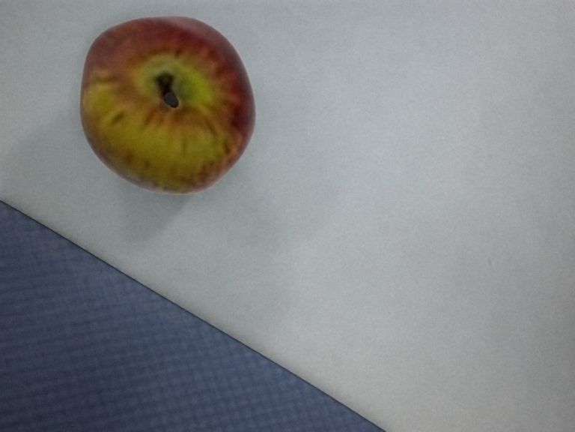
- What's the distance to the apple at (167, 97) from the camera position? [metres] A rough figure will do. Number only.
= 0.20
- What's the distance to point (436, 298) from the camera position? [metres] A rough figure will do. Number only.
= 0.28
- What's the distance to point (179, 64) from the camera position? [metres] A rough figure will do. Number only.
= 0.20
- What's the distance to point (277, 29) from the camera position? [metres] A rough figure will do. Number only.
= 0.29
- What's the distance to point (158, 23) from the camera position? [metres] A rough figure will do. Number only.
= 0.20
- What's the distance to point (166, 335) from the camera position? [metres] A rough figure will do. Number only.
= 0.24
